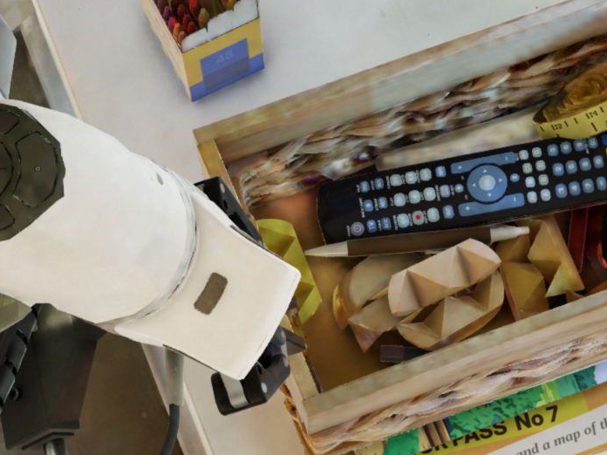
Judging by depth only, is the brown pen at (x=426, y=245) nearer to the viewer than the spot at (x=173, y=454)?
yes
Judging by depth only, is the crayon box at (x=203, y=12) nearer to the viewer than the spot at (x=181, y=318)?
no
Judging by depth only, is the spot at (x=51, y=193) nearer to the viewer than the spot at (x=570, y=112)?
yes
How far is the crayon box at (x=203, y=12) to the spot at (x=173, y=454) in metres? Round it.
roughly 1.2 m
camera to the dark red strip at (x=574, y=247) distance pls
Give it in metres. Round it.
roughly 1.7 m
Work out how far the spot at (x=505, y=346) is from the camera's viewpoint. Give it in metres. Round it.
roughly 1.6 m
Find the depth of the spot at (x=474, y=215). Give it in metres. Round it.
roughly 1.7 m
